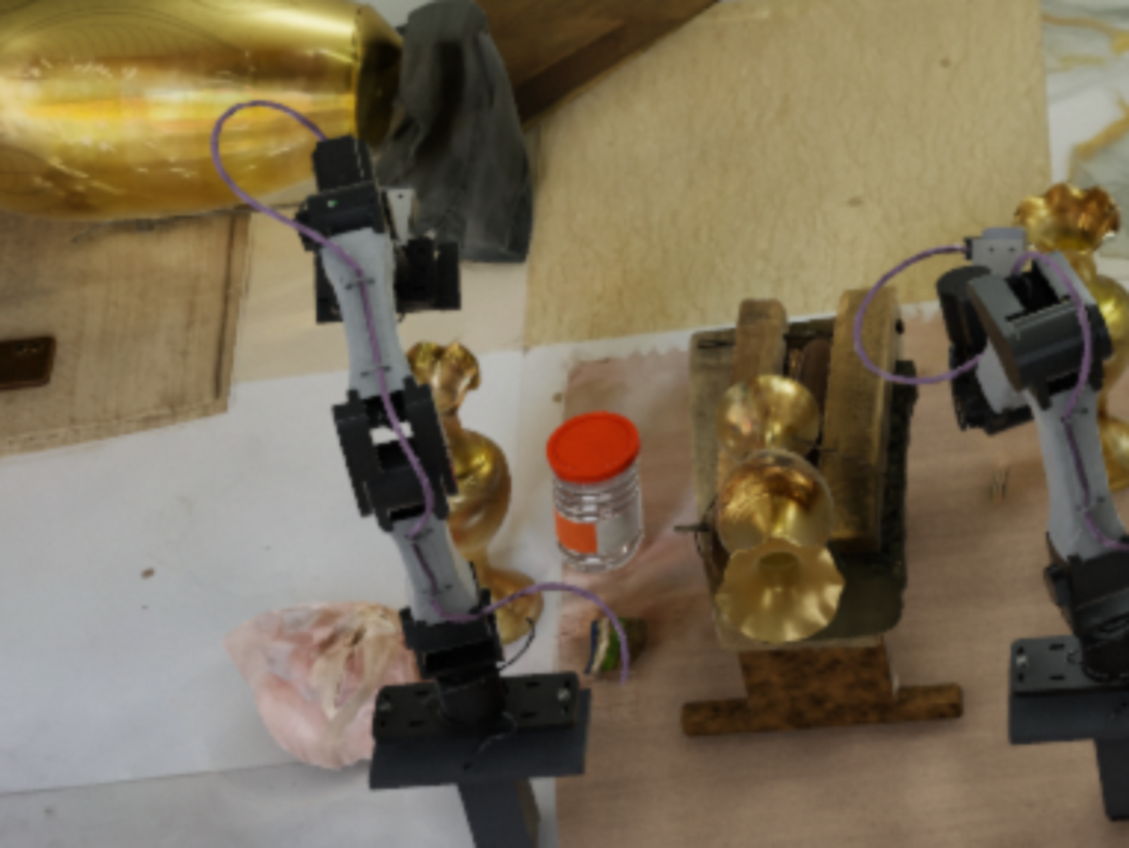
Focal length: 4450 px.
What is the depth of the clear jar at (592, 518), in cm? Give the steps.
Actual size: about 8.9 cm
Endpoints: (556, 522), (640, 513)
Size in the image = sqrt((640 - 556)^2 + (522 - 513)^2) = 84 px
Depth = focal length * actual size / size in the image = 4450 * 8.9 / 84 = 471.5 cm
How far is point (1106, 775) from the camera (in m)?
4.27
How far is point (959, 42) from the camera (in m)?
5.29
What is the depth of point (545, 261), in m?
5.10
